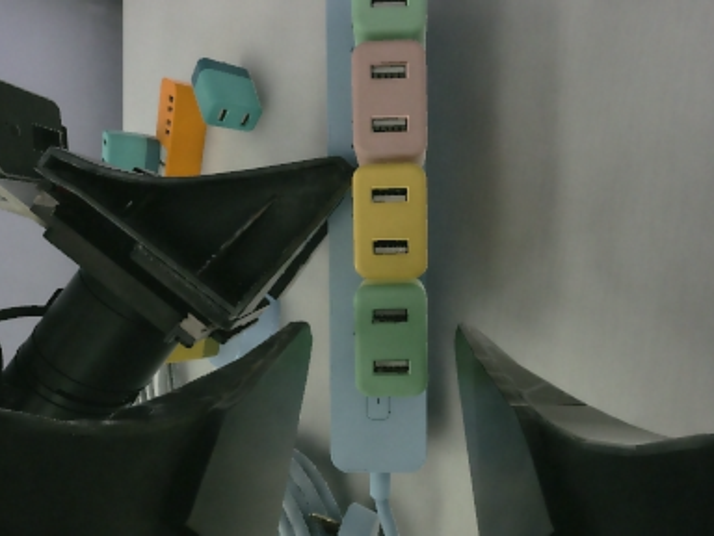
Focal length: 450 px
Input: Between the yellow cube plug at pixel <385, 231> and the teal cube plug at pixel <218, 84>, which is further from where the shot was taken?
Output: The teal cube plug
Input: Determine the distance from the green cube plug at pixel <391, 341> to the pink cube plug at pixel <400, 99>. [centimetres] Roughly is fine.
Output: Roughly 8 centimetres
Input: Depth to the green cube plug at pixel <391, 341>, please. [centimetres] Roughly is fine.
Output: Roughly 16 centimetres
